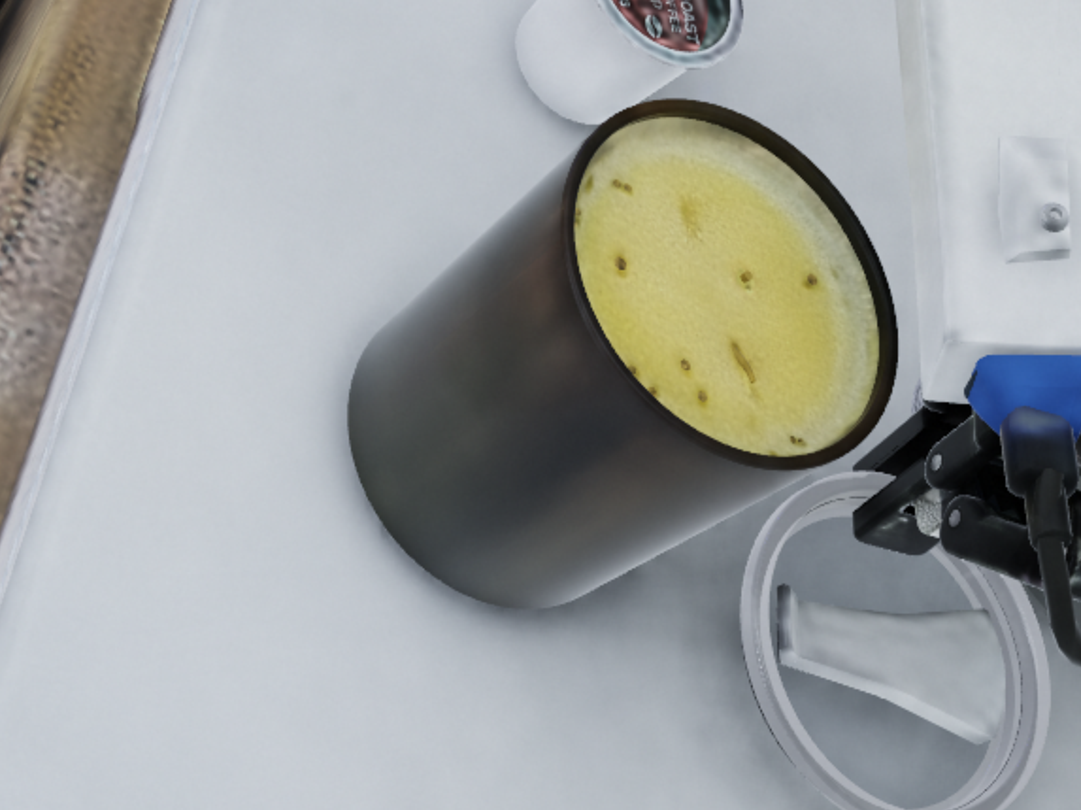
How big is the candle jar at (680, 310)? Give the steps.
Real size ≈ 12.9 cm
Edges: (360, 482), (856, 217)
Size in pixels = √((856 − 360)² + (482 − 217)²) = 562 px
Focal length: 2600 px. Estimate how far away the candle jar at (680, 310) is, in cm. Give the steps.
Depth = focal length × real size ÷ size in pixels = 2600 × 12.9 ÷ 562 = 59.7 cm
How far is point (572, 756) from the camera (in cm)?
61.4
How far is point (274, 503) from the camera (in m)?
0.595
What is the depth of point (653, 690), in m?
0.635
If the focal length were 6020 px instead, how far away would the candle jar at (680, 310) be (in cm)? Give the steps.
Depth = focal length × real size ÷ size in pixels = 6020 × 12.9 ÷ 562 = 138.2 cm
